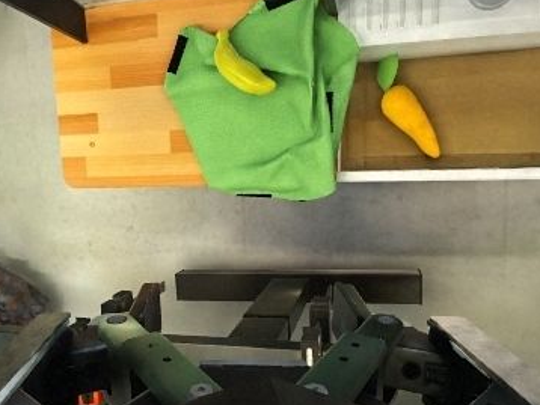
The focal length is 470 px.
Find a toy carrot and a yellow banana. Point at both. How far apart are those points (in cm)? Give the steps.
Toy carrot: at (401, 107), depth ≈ 61.3 cm
Yellow banana: at (258, 82), depth ≈ 56.3 cm
Offset across the image ≈ 18.9 cm
Depth offset = 61.3 − 56.3 = 5.0 cm
Distance = √(offset across the image² + depth offset²) = √(18.9² + 5.0²) = 19.6 cm
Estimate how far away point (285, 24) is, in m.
0.577
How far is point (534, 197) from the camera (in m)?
1.042
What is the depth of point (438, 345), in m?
0.143
